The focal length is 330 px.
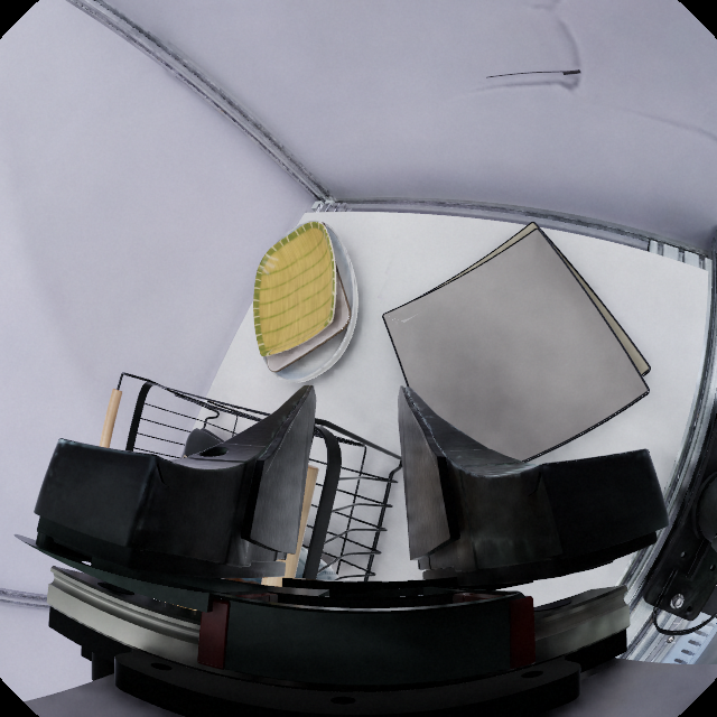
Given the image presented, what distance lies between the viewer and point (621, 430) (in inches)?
9.27

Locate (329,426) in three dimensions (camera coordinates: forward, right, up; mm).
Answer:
(239, -21, -50)

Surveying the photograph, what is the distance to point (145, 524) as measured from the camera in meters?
0.029

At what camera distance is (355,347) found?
44.7 cm

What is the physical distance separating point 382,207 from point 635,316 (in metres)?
0.482

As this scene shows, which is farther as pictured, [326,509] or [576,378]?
[576,378]

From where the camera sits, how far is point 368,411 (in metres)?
0.402

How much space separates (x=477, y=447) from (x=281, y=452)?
0.053 metres

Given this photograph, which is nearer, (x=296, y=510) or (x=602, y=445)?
(x=296, y=510)

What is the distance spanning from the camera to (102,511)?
26mm

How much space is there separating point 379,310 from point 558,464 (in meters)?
0.421

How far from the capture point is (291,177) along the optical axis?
2.049ft

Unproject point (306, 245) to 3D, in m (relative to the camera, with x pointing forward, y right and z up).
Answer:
(0.528, -0.087, 0.188)

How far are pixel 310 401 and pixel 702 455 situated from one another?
0.355 meters

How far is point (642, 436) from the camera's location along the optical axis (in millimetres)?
221

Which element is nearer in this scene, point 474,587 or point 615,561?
point 474,587

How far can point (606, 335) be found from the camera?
9.80 inches

